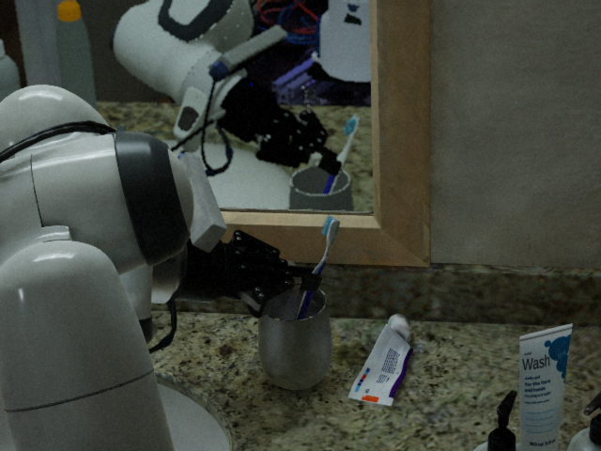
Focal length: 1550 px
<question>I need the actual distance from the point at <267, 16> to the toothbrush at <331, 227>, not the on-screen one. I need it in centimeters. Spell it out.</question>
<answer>twenty-five centimetres</answer>
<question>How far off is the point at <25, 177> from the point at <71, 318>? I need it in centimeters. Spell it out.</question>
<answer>fourteen centimetres</answer>
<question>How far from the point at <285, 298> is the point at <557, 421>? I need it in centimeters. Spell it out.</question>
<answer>thirty-three centimetres</answer>
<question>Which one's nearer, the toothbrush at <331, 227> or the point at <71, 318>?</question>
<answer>the point at <71, 318></answer>
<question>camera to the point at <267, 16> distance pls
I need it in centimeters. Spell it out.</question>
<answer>one hundred seventy-five centimetres</answer>
